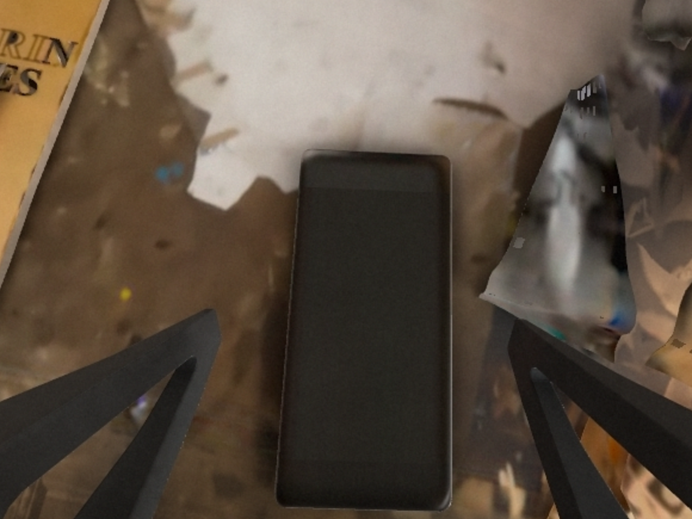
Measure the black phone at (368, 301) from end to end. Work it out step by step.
True size ≈ 16.5 cm
Edge pixels: (362, 509), (373, 151)
Apparent size = √((373 - 362)² + (509 - 151)²) = 358 px
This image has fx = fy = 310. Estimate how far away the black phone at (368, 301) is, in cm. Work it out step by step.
Depth = focal length · true size / apparent size = 310 · 16.5 / 358 = 14.3 cm
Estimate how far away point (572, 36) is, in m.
0.193
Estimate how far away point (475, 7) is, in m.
0.194
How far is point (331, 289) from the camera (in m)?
0.152
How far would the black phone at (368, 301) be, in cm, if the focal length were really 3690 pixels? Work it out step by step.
Depth = focal length · true size / apparent size = 3690 · 16.5 / 358 = 170.1 cm
